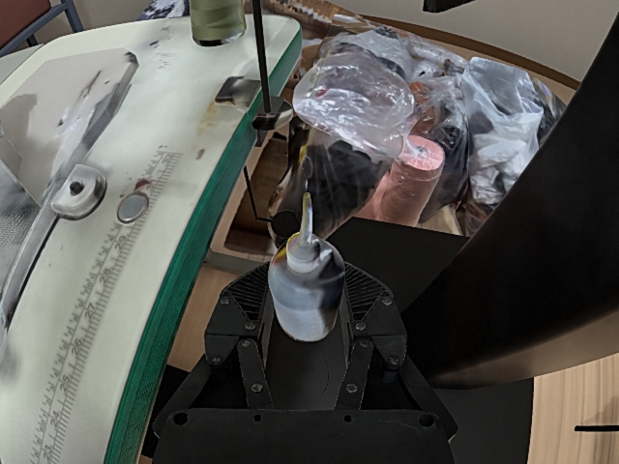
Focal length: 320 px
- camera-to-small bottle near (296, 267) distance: 14 cm
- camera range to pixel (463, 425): 48 cm
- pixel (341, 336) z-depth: 58 cm
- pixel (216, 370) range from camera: 11 cm
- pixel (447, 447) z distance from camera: 6 cm
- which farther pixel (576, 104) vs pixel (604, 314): pixel (576, 104)
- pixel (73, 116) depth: 24 cm
